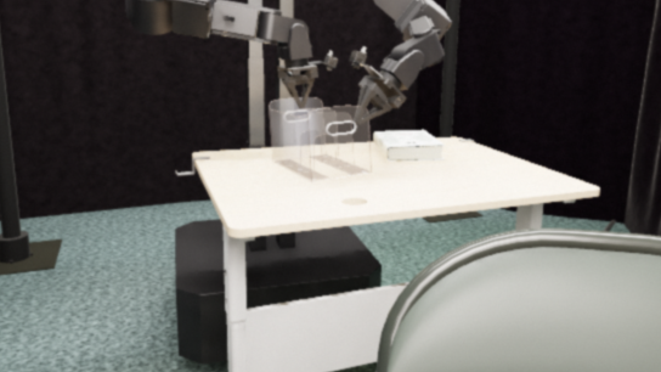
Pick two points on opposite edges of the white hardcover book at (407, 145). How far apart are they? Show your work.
Actual span ≈ 18.0 cm
Edges: (378, 146), (444, 144)
Apparent span = √((444 − 378)² + (146 − 144)²) = 66 px
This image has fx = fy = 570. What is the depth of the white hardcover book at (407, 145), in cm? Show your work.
Distance from the camera = focal length × actual span ÷ apparent span = 570 × 18.0 ÷ 66 = 155.5 cm
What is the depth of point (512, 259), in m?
0.565
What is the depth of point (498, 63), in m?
3.009
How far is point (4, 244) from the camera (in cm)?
225.5
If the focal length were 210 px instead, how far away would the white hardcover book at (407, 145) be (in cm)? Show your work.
Distance from the camera = focal length × actual span ÷ apparent span = 210 × 18.0 ÷ 66 = 57.3 cm
